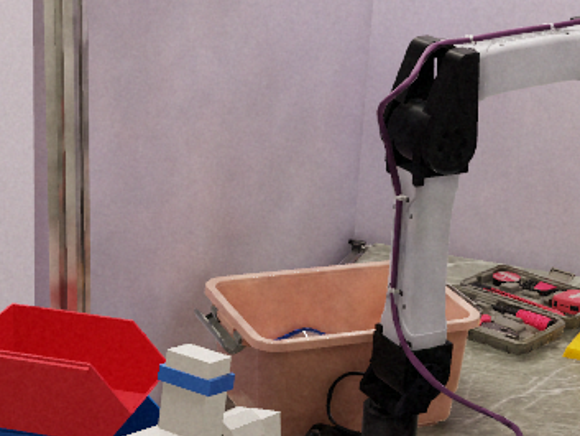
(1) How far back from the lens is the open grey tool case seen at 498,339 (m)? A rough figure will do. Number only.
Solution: 1.9
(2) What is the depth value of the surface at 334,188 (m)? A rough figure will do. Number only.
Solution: 2.2
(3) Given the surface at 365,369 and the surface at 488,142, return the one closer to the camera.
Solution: surface at 365,369
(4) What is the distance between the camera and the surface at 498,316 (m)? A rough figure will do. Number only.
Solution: 2.0
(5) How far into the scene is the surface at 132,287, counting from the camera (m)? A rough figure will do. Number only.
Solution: 1.6
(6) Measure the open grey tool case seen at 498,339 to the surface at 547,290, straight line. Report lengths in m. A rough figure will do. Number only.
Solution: 0.2
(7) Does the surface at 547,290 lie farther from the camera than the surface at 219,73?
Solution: Yes.
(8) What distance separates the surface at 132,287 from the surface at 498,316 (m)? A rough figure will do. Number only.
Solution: 0.7
